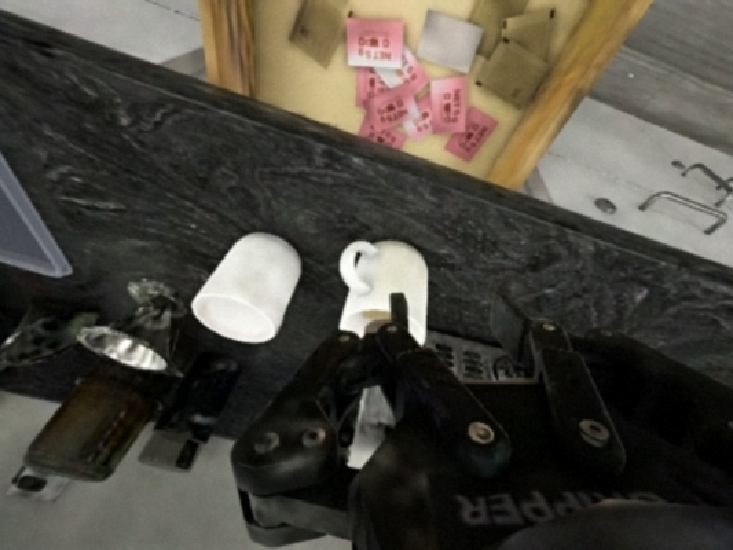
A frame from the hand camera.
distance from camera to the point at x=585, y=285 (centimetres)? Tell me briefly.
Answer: About 30.1 centimetres from the camera.
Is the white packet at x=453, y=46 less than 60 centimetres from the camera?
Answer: yes
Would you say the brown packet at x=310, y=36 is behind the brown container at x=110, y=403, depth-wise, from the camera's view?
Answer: no
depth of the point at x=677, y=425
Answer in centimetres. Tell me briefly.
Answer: About 9.0 centimetres from the camera.
